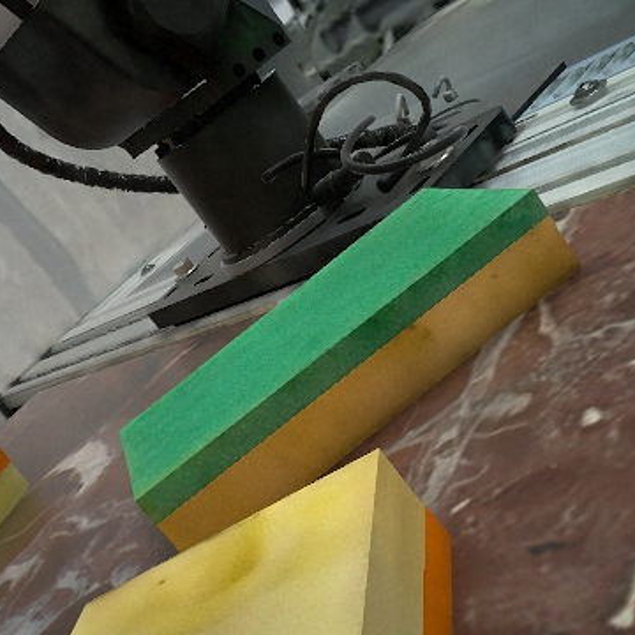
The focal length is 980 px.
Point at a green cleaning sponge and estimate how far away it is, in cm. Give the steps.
Pixel: (387, 288)
Endpoints: (144, 513), (539, 197)
Span in the image = √((539 - 144)² + (513 - 197)²) = 506 px
Physical span ≈ 11.4 cm
Distance from the camera = focal length · physical span / span in the image = 980 · 11.4 / 506 = 22.1 cm
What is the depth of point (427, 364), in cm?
22.4
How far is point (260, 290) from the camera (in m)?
0.407
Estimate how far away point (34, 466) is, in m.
0.426
